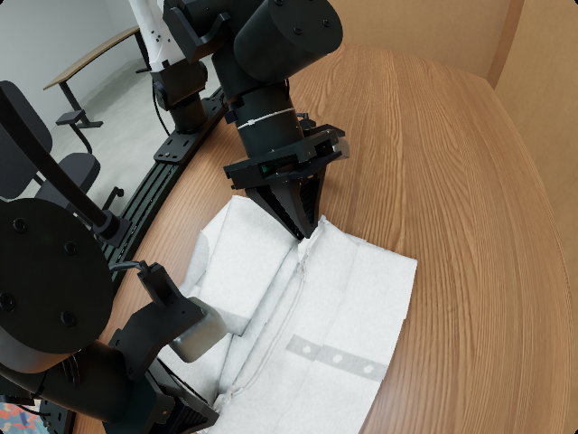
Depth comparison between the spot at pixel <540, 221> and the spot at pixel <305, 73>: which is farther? spot at pixel <305, 73>
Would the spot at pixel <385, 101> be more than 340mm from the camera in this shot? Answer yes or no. Yes.
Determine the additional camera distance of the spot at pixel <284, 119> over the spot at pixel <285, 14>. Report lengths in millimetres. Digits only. 87
